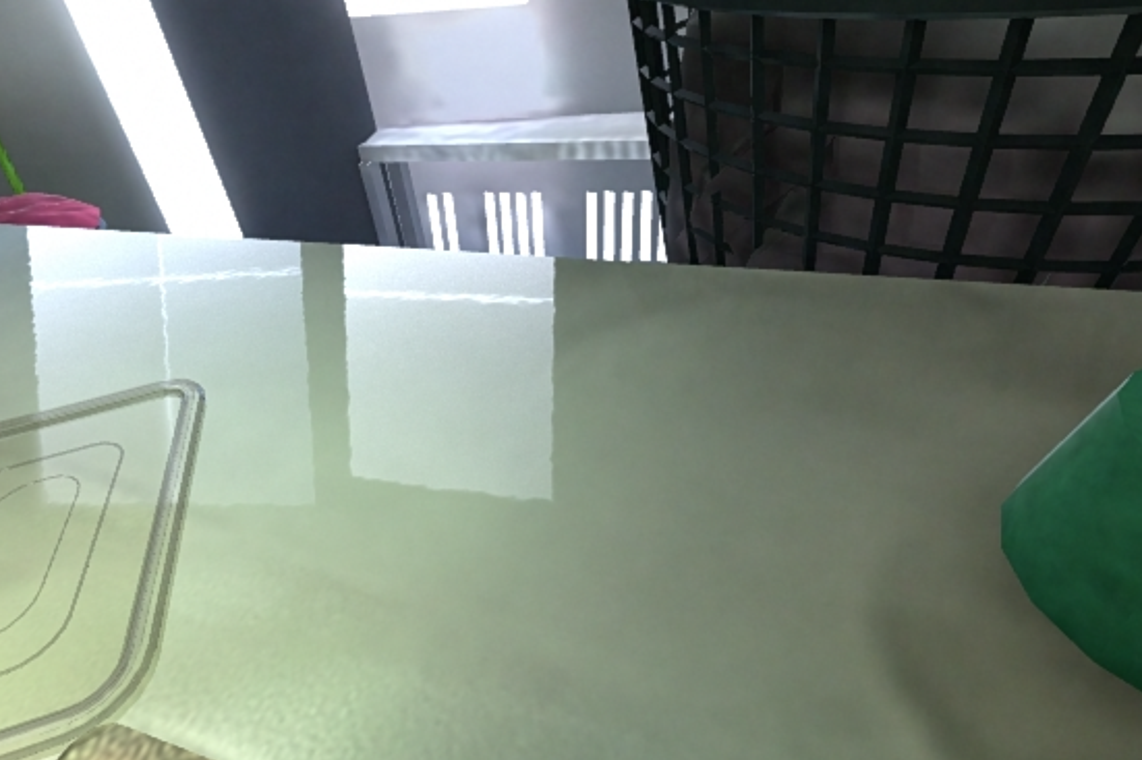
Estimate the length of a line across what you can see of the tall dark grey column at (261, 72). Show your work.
Actual size ≈ 28.3 cm
Opposite edges: (184, 91), (356, 49)
Size in pixels = √((356 - 184)² + (91 - 49)²) = 177 px
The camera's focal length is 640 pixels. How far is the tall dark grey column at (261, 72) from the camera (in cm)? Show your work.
Distance from the camera = focal length × actual size / size in pixels = 640 × 28.3 / 177 = 102.3 cm
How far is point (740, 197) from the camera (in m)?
0.353
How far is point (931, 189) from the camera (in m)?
0.296
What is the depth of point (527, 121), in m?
1.130
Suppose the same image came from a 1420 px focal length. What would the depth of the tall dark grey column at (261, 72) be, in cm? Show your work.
Distance from the camera = focal length × actual size / size in pixels = 1420 × 28.3 / 177 = 227.0 cm
